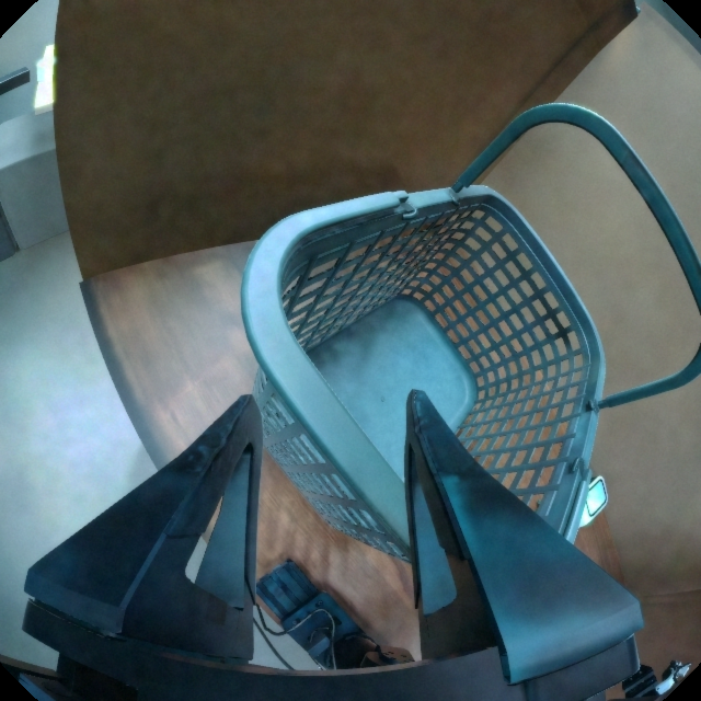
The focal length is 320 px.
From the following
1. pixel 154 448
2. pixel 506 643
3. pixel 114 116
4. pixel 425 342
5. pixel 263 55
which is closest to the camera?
pixel 506 643

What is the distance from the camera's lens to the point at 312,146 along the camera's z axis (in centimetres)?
36.5

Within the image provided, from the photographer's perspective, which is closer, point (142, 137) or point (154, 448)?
point (142, 137)

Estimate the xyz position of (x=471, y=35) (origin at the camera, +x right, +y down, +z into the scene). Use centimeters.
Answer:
(15.8, -41.0, 25.7)

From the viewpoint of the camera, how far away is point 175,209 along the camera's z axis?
34.1cm

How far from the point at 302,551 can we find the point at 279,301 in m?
0.338

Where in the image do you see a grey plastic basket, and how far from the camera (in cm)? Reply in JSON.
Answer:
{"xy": [356, 380], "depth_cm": 44.7}

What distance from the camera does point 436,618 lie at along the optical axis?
49 millimetres

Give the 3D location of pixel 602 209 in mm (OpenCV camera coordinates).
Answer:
(518, -289, 477)

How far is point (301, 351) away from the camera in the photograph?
0.444 feet

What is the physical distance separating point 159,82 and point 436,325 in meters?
0.528

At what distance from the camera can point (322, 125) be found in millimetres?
338

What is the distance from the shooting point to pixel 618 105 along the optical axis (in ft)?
1.106

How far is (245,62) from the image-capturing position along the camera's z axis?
0.213 metres

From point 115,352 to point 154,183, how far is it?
20.7 cm

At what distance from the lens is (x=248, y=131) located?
0.296 m

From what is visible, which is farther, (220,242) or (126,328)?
(220,242)

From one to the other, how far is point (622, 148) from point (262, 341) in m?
0.296
